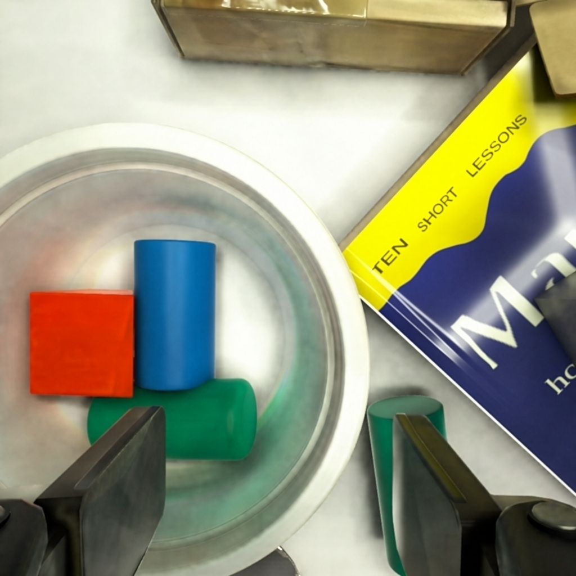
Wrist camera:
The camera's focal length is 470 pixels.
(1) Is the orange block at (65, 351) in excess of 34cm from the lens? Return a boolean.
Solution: false
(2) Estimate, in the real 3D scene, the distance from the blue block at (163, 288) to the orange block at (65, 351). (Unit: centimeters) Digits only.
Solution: 4.6
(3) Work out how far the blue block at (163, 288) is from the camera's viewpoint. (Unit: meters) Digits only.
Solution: 0.175
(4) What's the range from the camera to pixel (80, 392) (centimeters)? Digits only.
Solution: 18.1
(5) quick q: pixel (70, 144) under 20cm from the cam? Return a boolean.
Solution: true
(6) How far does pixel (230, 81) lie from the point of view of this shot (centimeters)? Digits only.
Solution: 20.5
